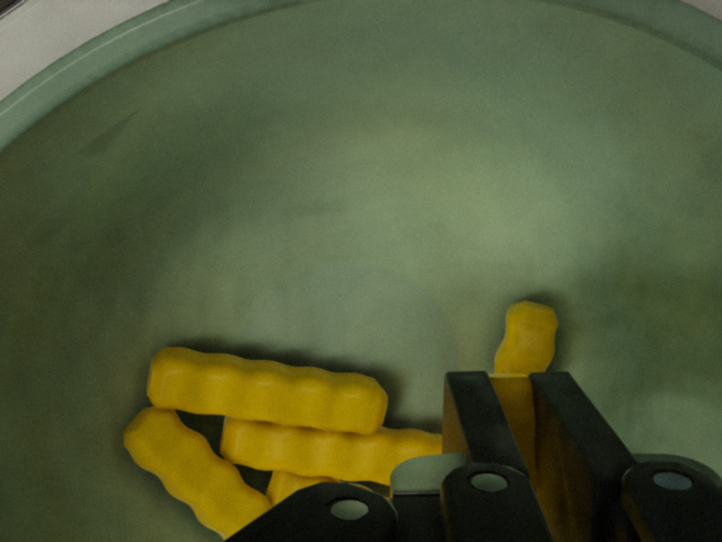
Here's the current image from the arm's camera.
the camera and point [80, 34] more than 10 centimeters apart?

Yes.

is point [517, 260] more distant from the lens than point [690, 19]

Yes.

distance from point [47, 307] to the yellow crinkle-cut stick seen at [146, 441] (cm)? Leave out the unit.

3.6

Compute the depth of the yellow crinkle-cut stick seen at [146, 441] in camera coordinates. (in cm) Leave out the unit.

18.9

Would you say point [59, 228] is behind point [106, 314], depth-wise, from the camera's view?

No.

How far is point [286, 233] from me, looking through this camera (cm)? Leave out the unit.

19.8

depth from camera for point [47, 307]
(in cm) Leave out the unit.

16.9

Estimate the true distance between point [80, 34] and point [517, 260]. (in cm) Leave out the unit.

10.0

